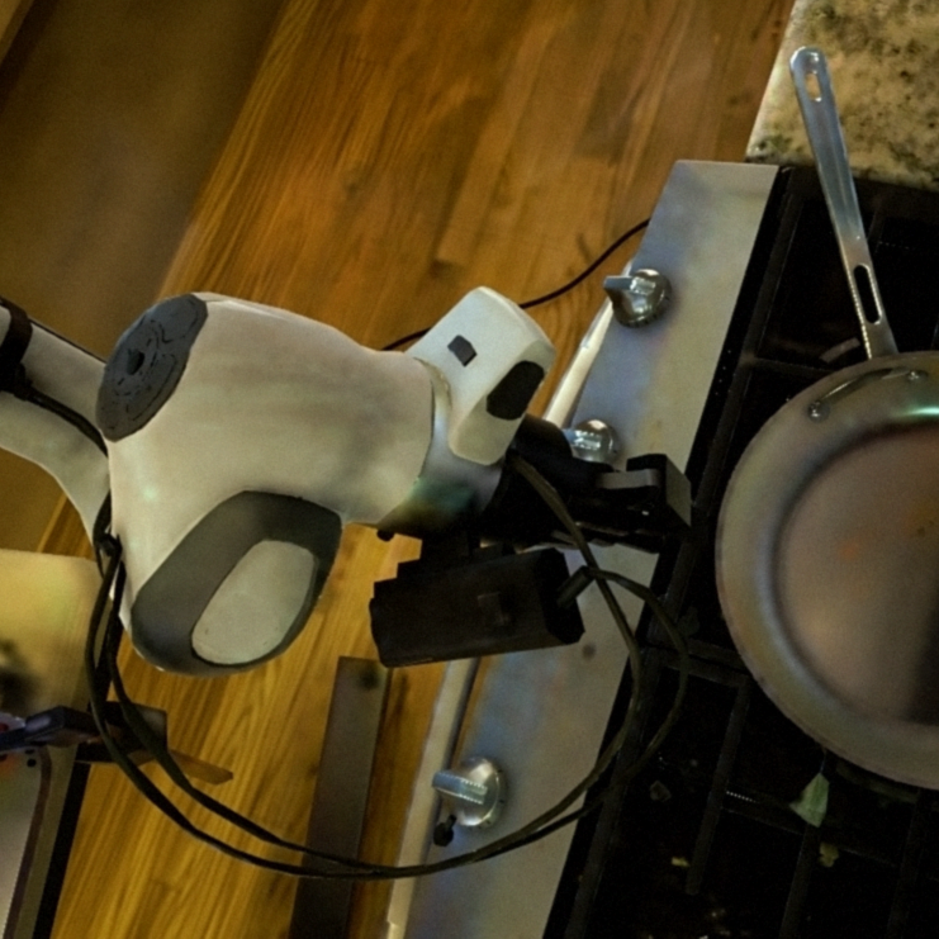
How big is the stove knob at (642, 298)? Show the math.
Physical size ≈ 4.4 cm
Edges: (612, 304), (671, 293)
Apparent size = √((671 - 612)² + (304 - 293)²) = 60 px
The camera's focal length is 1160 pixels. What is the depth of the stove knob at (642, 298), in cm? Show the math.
Depth = focal length · physical size / apparent size = 1160 · 4.4 / 60 = 85.1 cm
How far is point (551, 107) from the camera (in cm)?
202.2
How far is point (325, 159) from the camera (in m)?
2.086
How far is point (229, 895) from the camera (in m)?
1.690
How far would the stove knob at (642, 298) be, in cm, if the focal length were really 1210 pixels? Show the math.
Depth = focal length · physical size / apparent size = 1210 · 4.4 / 60 = 88.7 cm
